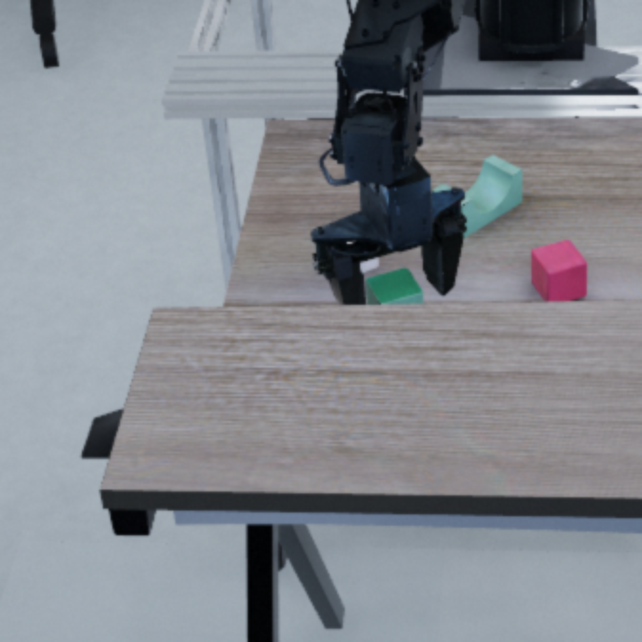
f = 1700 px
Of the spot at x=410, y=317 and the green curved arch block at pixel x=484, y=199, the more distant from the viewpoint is the green curved arch block at pixel x=484, y=199.
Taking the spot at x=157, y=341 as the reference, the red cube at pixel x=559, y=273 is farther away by 19.0 cm.
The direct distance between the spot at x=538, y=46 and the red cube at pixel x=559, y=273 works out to 31.3 cm.
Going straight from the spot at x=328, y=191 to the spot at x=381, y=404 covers 41.5 cm.
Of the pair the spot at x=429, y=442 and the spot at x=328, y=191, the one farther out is the spot at x=328, y=191.
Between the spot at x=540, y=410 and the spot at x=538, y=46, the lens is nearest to the spot at x=540, y=410.
